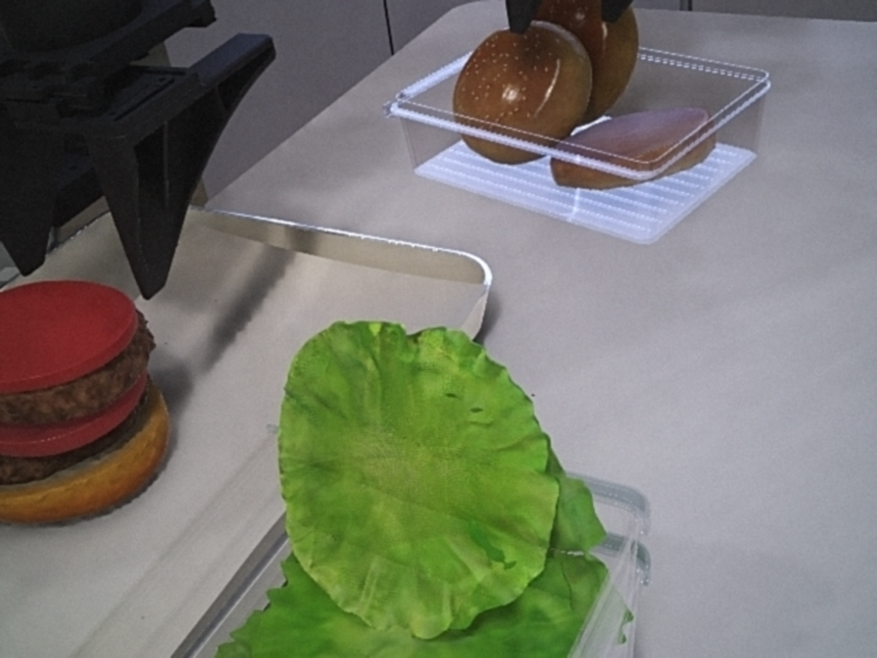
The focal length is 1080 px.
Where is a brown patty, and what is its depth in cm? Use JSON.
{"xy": [60, 405], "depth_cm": 43.3}
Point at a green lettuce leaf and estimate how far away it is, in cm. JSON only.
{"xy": [370, 417], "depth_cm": 35.9}
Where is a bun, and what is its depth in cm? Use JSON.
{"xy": [133, 462], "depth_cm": 45.9}
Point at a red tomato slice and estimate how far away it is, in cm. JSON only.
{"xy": [41, 343], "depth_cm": 44.6}
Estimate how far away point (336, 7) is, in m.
1.442
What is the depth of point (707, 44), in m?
0.803
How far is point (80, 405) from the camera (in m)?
0.436
